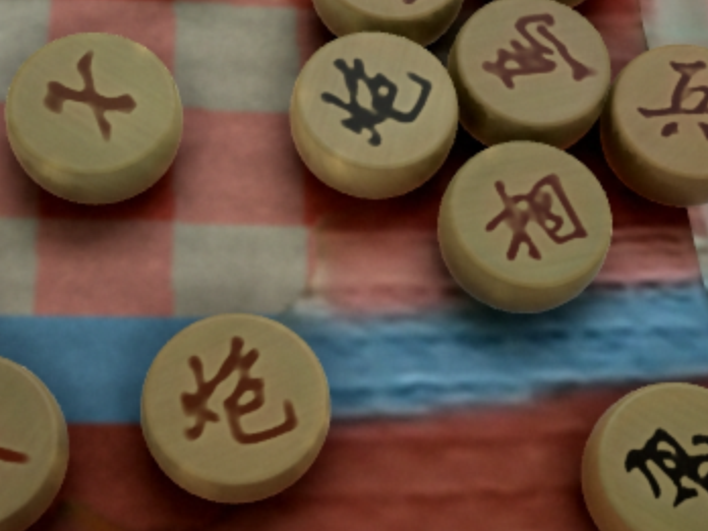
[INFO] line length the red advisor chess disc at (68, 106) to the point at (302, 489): 6.7 centimeters.
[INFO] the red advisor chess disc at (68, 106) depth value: 19.4 centimeters.
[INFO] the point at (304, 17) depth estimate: 21.7 centimeters.
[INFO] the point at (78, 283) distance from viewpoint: 19.3 centimeters.
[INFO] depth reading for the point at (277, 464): 17.3 centimeters.
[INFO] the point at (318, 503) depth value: 18.2 centimeters.
